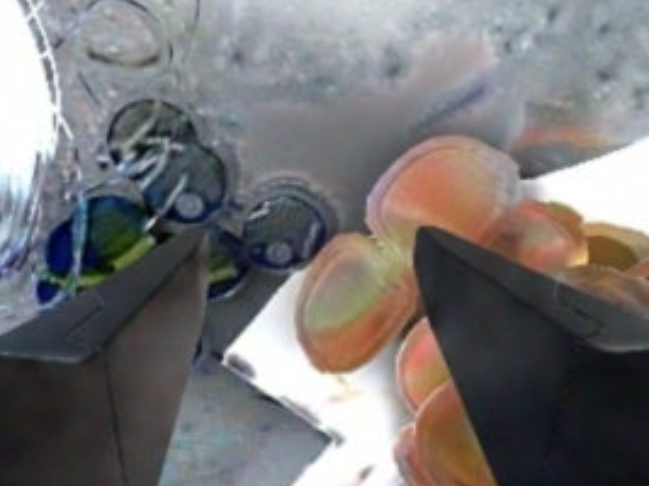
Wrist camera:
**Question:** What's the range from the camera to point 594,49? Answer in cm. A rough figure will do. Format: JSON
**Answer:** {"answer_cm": 17}

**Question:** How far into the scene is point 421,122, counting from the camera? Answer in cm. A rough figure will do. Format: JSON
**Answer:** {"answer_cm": 17}

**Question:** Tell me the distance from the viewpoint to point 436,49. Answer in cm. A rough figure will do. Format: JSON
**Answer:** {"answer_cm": 16}

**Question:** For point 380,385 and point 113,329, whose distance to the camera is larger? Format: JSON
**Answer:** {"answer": "point 380,385"}

